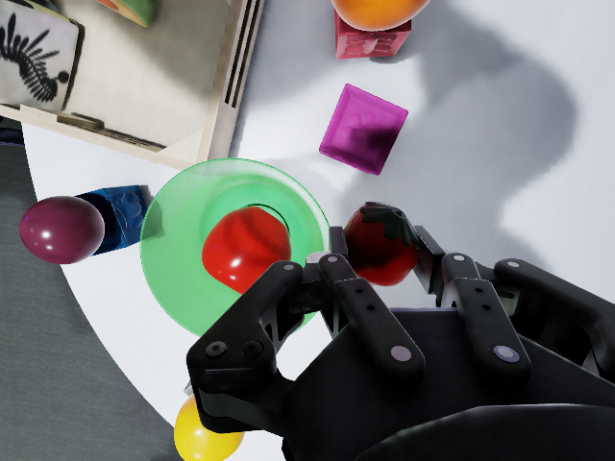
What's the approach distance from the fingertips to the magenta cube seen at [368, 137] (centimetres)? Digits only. 9.4
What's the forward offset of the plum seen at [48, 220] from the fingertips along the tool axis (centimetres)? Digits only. 3.8
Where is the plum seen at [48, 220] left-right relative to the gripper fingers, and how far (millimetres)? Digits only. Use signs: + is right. -224
